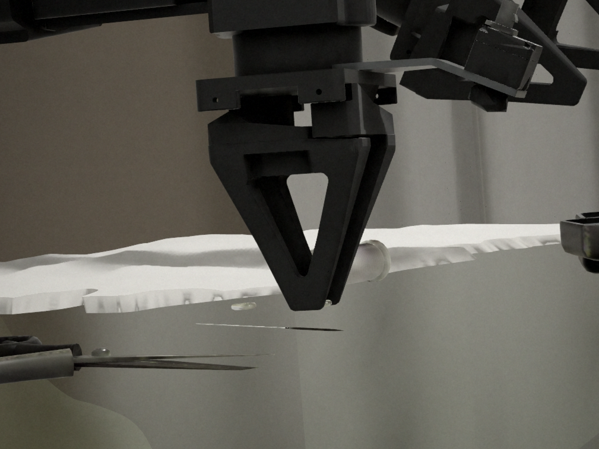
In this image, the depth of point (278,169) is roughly 83.7 cm.
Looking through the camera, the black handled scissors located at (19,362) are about 64.5 cm away.
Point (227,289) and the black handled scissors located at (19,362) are 31.0 cm apart.
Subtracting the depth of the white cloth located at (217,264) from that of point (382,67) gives -23.2 cm.
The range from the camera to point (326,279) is 84.2 cm.
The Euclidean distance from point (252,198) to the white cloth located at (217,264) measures 22.5 cm.
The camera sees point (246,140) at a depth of 83.1 cm.
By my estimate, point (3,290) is 101.3 cm from the camera.
